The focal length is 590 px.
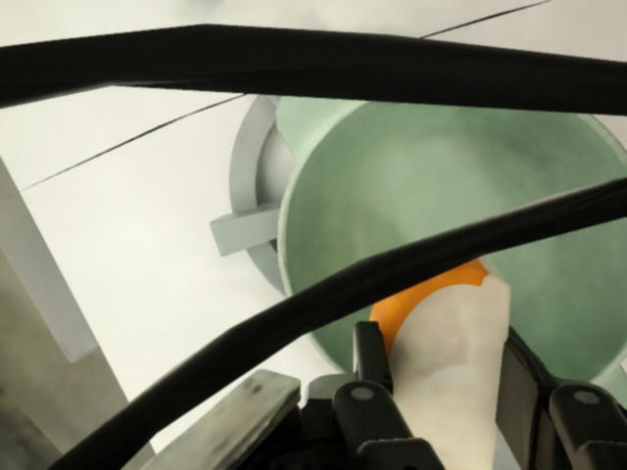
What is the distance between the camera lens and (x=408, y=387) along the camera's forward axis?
154mm

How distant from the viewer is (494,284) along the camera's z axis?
143mm

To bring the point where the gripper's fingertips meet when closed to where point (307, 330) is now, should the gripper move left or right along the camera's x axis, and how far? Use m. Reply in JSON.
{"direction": "left", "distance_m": 0.033}

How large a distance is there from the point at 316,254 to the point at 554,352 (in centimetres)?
9.4

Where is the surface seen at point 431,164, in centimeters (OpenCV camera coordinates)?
(4.7, -2.8, 23.4)

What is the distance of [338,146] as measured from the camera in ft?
0.704

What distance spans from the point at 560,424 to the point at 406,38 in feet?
0.275

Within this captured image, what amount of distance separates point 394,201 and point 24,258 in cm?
50.2

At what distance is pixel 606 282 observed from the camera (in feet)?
0.669

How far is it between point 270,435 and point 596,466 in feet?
0.172

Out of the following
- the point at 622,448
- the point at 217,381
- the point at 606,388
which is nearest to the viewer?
the point at 217,381

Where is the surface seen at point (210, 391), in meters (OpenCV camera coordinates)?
(-0.011, 0.016, 0.061)

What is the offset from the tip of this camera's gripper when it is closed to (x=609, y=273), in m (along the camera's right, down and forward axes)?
(0.070, -0.019, 0.039)

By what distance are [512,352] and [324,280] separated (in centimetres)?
8.9

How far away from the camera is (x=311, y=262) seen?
0.744ft

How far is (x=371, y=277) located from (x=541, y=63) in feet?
0.094

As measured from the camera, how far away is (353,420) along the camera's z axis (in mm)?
107

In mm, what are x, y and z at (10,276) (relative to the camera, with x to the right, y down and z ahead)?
(-741, 102, 1438)

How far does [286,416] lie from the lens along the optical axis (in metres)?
0.108

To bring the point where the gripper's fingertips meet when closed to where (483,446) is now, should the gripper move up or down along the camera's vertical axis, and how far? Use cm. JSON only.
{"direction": "down", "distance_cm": 2.3}

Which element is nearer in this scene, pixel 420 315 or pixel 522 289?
pixel 420 315

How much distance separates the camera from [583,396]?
0.117 meters

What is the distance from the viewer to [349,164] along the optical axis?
0.754ft

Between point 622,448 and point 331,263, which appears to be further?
point 331,263

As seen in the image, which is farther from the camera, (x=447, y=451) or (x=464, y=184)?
(x=464, y=184)

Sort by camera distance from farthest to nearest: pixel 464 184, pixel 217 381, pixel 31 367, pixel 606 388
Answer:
pixel 31 367, pixel 464 184, pixel 606 388, pixel 217 381

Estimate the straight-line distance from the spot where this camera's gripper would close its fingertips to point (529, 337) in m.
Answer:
0.080
